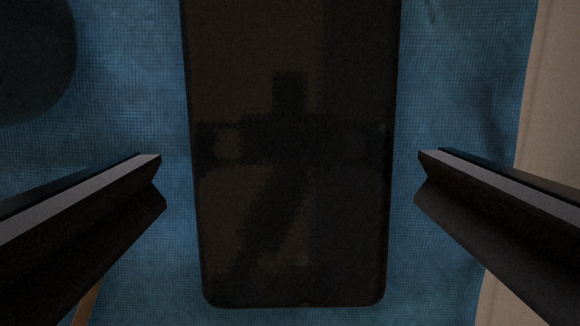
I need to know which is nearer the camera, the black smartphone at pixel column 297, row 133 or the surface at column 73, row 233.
surface at column 73, row 233
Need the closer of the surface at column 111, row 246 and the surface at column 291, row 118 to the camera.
surface at column 111, row 246
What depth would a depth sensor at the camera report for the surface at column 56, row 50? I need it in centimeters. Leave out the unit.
10.8
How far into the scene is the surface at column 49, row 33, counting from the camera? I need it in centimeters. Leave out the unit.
10.3
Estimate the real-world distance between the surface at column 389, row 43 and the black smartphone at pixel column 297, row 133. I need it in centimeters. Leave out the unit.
4.7
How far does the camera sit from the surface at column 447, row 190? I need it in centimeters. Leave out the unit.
10.0
